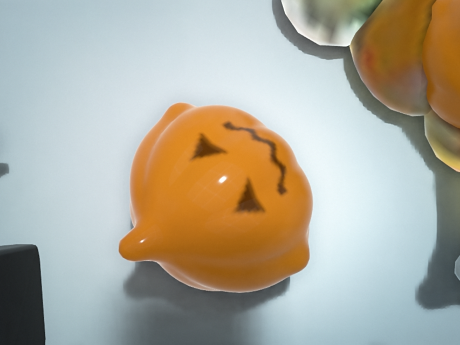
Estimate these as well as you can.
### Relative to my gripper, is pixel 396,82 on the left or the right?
Hmm, right.

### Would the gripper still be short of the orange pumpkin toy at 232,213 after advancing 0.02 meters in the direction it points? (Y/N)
Y

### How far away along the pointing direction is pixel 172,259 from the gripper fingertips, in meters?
About 0.040 meters, forward only.

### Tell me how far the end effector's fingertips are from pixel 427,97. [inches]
I estimate 3.0 inches.

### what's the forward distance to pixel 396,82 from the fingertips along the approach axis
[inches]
2.7 inches ahead.

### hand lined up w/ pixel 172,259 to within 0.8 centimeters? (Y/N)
N

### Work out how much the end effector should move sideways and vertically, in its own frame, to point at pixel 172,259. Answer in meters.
Go 0.014 meters to the left and 0.014 meters down.

